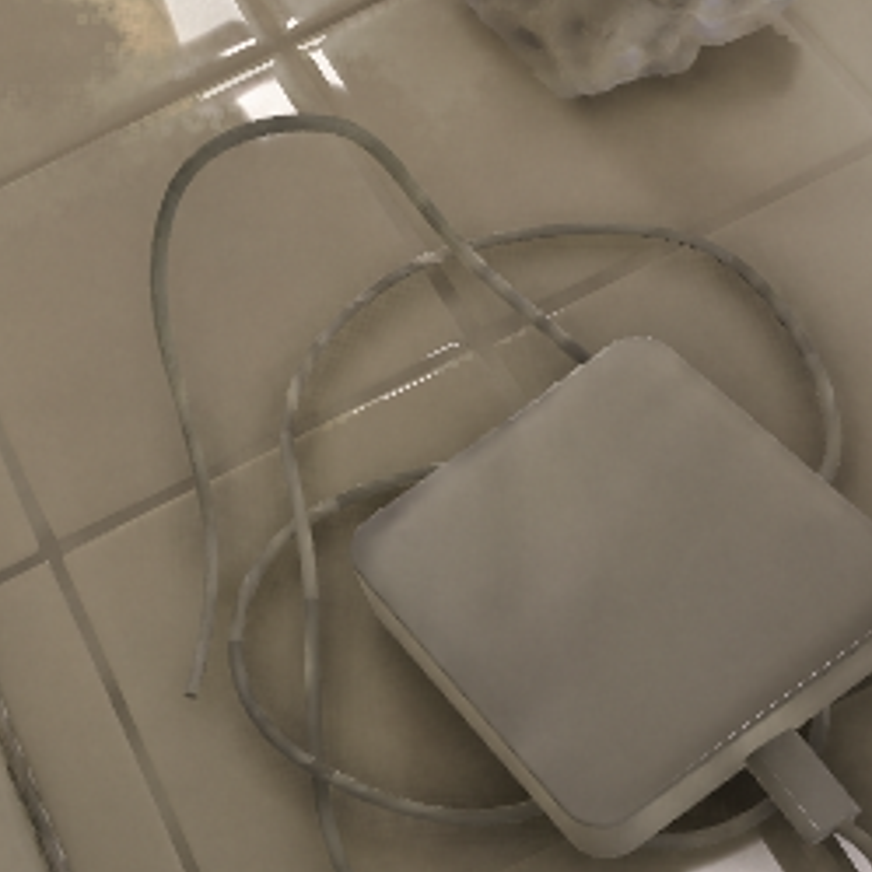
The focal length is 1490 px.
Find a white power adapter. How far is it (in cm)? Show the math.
Location: (649, 502)
Edge pixels: (504, 423), (843, 819)
Size in the image = sqrt((843 - 504)^2 + (819 - 423)^2) = 521 px
Actual size ≈ 9.7 cm
Depth = focal length * actual size / size in the image = 1490 * 9.7 / 521 = 27.7 cm
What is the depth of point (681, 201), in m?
0.351
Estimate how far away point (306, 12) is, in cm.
40.0
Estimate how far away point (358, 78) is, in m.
0.386
